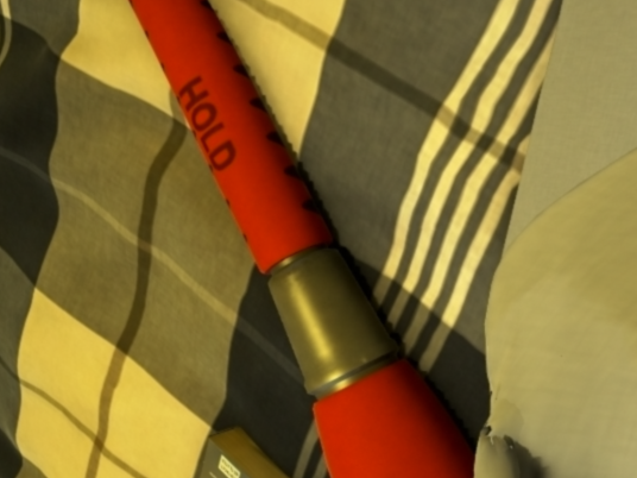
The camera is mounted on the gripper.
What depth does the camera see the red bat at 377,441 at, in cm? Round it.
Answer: 31 cm.
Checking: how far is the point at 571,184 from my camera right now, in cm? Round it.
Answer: Roughly 27 cm.
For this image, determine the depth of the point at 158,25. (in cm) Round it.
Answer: 36 cm.
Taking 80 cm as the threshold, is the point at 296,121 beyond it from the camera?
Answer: nope
